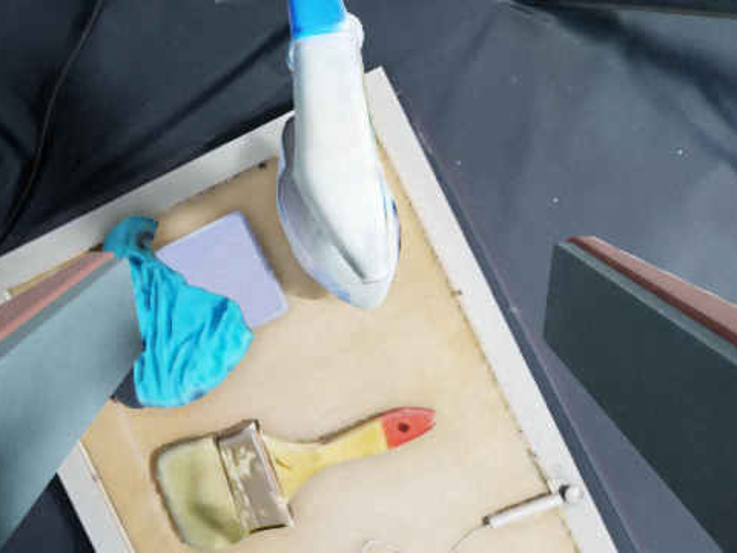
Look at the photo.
- Any idea how far the white cable at 555,500 is from the phone at 208,254?
- It comes to 0.263 metres.
- Which is closer to where the photo was taken from, point 565,306 or the white cable at 555,500?
- Closer: point 565,306
- Which is at a greater distance from the camera, point 677,452 or the paint brush at 247,496?
- The paint brush at 247,496 lies farther out.
- Please estimate how far the paint brush at 247,496 lies from point 380,523.
- Around 0.087 metres, point to point.
- How far apart, point to point, are point 332,351 and point 565,306?
- Looks like 0.250 metres.
- I want to know how far the phone at 208,254 is from the camera.
- About 0.318 metres from the camera.
- distance from camera to point 135,171?
- It's 0.358 metres away.
